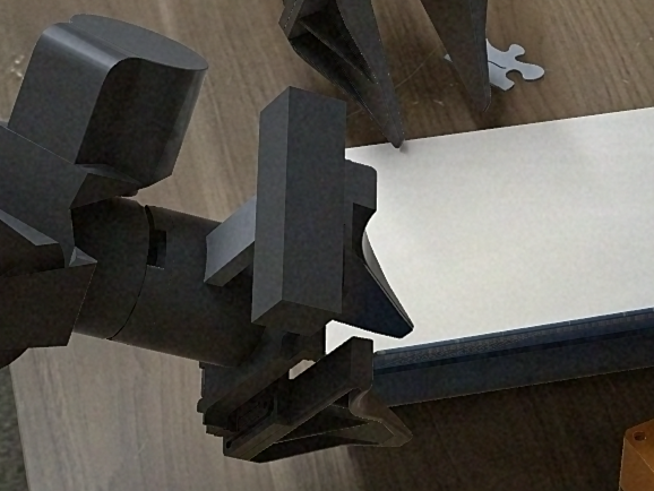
**Question:** If I'm looking through this camera, how far away is the point at x=369, y=170 (feet)? Just the number.
**Answer:** 3.7

**Question:** does the point at x=139, y=130 sit closer to the lens than the point at x=622, y=129 does
**Answer:** Yes.

**Question:** The point at x=491, y=364 — depth (feet)? Just the number.
**Answer:** 4.1

**Question:** Give the depth of the point at x=136, y=461 relative to the camera. Report lengths in feet. Just the number.
**Answer:** 4.1

**Question:** Do you think the point at x=497, y=265 or the point at x=80, y=53 is closer to the camera?
**Answer:** point at x=80, y=53

**Question:** If I drew a straight line from the point at x=497, y=265 to the point at x=136, y=461, how long would it be (feet)? Just the number.
**Answer:** 0.6

